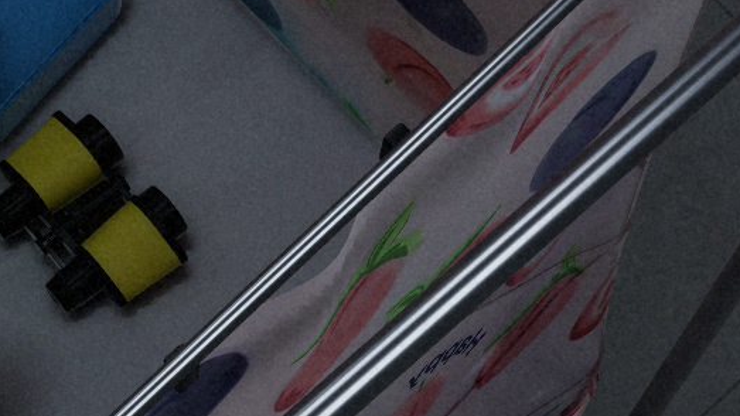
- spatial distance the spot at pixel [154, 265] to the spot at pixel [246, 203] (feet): 0.4
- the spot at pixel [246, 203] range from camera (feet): 7.2
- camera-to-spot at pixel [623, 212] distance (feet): 6.0
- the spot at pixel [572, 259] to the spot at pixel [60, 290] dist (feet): 1.7
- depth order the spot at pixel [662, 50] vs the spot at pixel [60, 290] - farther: spot at pixel [60, 290]
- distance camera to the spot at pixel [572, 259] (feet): 5.9
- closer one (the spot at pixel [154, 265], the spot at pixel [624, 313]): spot at pixel [154, 265]
